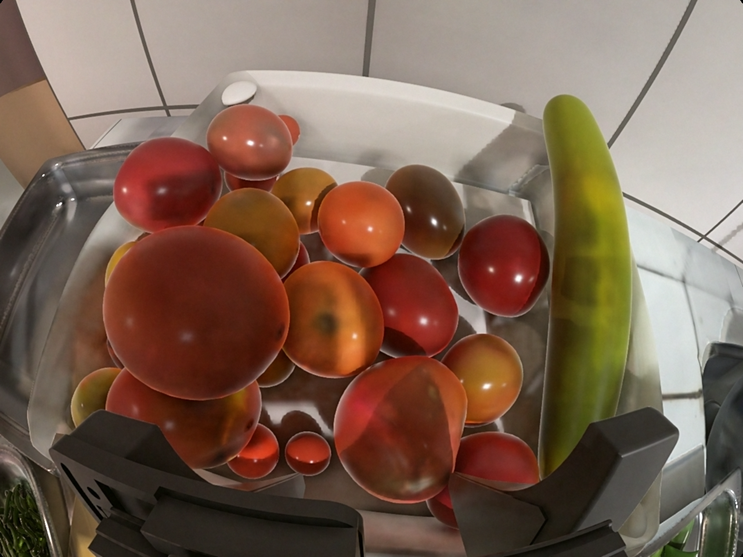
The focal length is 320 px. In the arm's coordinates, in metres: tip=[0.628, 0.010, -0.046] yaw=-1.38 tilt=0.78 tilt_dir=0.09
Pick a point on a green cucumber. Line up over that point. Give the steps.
Green cucumber: pixel (593, 255)
Spot straight below the gripper: (369, 473)
Gap right in the image ≈ 0.145 m
Gap up in the image ≈ 0.123 m
Image right, in the arm's axes = (cos(yaw), sin(yaw)) = (cos(-1.38), sin(-1.38)) = (0.190, -0.982)
Image up, in the arm's axes = (-sin(yaw), cos(yaw)) = (0.982, 0.190)
Move = gap right * image right + gap up * image up = 0.145 * (0.190, -0.982) + 0.123 * (0.982, 0.190) = (0.148, -0.119) m
Goal = tip + move = (0.628, 0.010) + (0.148, -0.119) = (0.776, -0.109) m
Distance to move = sqrt(0.148^2 + (-0.119)^2) = 0.190 m
Already lined up (within 0.02 m)? 0.190 >= 0.02, so no
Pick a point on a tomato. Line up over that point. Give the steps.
Tomato: pixel (378, 231)
Spot straight below the gripper: (369, 473)
Gap right in the image ≈ -0.001 m
Gap up in the image ≈ 0.133 m
Image right, in the arm's axes = (cos(yaw), sin(yaw)) = (cos(-1.38), sin(-1.38)) = (0.190, -0.982)
Image up, in the arm's axes = (-sin(yaw), cos(yaw)) = (0.982, 0.190)
Move = gap right * image right + gap up * image up = -0.001 * (0.190, -0.982) + 0.133 * (0.982, 0.190) = (0.130, 0.026) m
Goal = tip + move = (0.628, 0.010) + (0.130, 0.026) = (0.758, 0.036) m
Distance to move = sqrt(0.130^2 + 0.026^2) = 0.133 m
Already lined up (within 0.02 m)? 0.133 >= 0.02, so no
